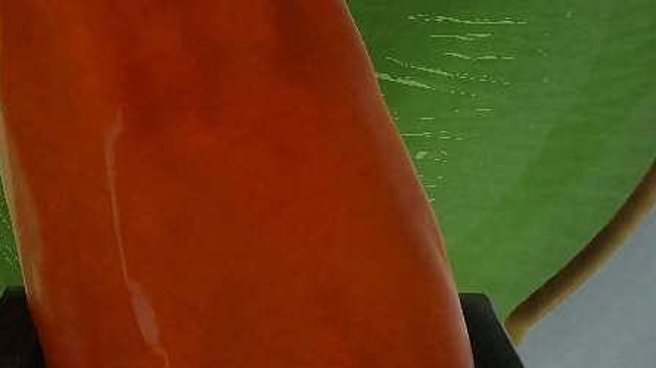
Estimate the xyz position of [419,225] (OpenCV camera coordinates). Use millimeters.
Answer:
(8, 4, 105)

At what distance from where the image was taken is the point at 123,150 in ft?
0.33

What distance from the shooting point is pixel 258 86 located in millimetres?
102

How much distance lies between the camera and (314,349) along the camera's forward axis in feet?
0.32

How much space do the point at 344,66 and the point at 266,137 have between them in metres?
0.01

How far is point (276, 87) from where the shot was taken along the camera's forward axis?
10.3 cm

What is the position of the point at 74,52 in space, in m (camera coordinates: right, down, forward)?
(-0.021, -0.011, 0.102)

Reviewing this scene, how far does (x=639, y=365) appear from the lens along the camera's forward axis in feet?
0.70

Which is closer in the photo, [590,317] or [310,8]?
[310,8]

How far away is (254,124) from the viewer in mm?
101

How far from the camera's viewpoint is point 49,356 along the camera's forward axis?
0.354 ft

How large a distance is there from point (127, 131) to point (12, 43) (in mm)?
15

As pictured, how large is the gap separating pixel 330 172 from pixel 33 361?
32 millimetres

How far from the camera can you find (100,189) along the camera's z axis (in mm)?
99

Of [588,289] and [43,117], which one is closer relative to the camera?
[43,117]

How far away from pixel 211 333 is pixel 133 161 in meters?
0.01

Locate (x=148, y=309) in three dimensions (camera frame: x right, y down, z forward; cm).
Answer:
(-1.4, 1.0, 9.7)

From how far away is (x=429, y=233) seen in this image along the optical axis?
107 mm

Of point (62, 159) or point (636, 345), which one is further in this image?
point (636, 345)
